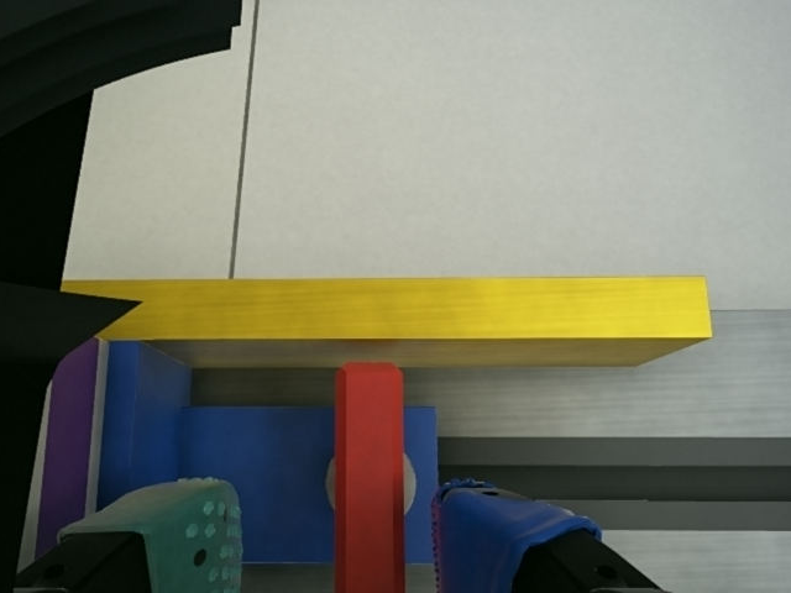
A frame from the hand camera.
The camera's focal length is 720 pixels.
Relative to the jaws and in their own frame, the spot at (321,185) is 0.3 inches left, 2.0 inches up and 5.4 inches forward.
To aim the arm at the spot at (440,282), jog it 0.8 inches right and 1.5 inches up.
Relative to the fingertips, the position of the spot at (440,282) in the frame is higher.
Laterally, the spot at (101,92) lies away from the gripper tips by 3.5 inches left.
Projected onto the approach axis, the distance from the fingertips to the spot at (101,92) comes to 6.1 inches.
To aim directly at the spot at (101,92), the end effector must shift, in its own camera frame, up.
